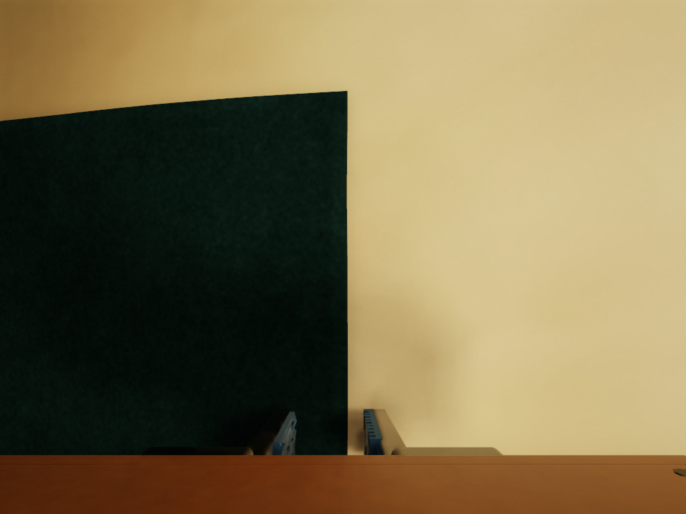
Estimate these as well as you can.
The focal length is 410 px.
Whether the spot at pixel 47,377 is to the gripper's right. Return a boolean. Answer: False
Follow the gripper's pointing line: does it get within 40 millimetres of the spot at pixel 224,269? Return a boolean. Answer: False
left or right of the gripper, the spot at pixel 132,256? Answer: Left
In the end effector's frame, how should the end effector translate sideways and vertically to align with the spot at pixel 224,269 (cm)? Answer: 5.0 centimetres to the left; 7.1 centimetres up
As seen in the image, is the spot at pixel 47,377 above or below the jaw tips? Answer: Above
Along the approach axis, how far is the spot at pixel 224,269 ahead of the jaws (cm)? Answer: 1.6 centimetres
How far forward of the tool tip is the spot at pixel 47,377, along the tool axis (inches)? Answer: 2.0 inches
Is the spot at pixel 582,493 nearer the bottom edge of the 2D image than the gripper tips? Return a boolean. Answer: True
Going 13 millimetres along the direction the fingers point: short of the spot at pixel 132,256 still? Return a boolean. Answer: True
